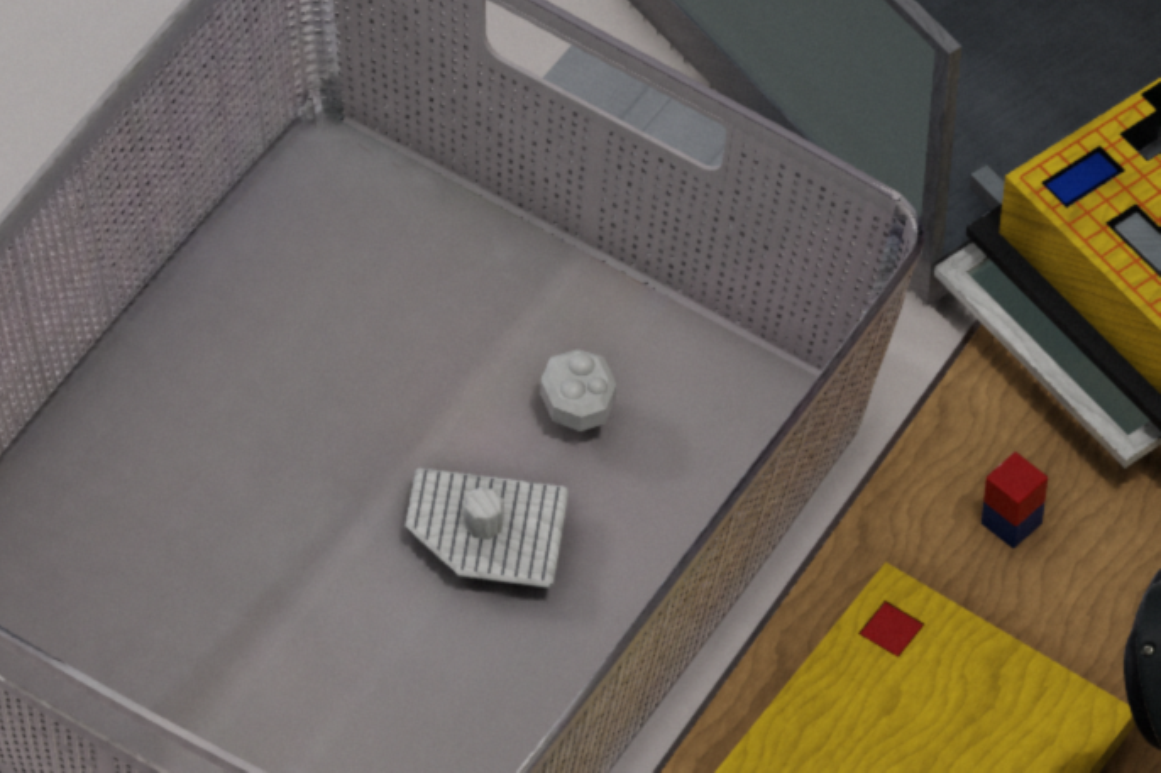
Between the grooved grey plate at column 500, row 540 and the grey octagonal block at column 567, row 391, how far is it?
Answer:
approximately 0.06 m
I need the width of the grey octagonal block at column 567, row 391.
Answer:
approximately 0.03 m
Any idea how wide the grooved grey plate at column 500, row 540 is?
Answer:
approximately 0.06 m
